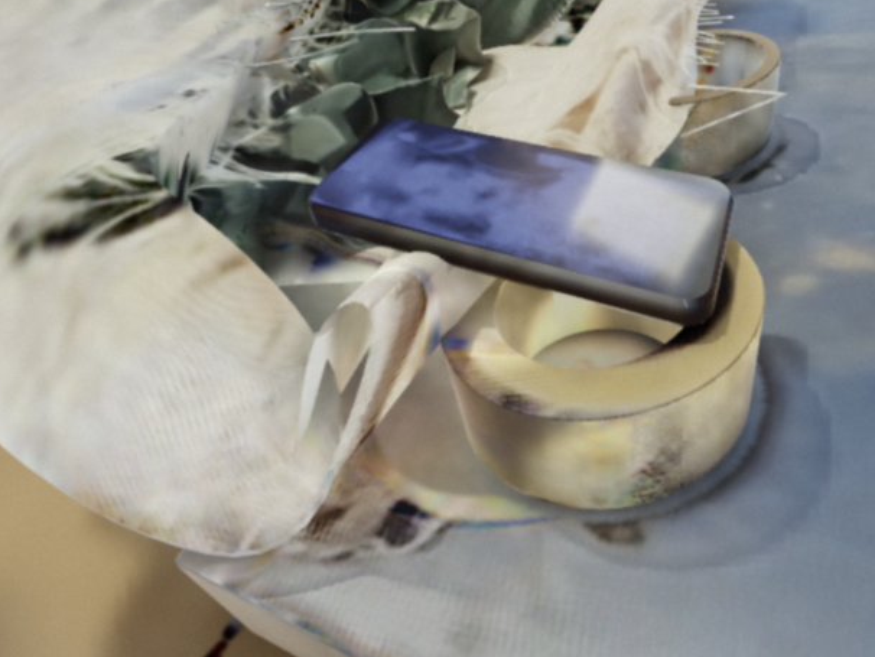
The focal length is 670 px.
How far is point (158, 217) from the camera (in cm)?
24.8
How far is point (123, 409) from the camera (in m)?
0.242
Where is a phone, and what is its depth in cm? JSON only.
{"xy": [627, 210], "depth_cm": 23.9}
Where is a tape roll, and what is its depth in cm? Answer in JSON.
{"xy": [555, 432], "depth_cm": 20.8}
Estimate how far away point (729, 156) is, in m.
0.347
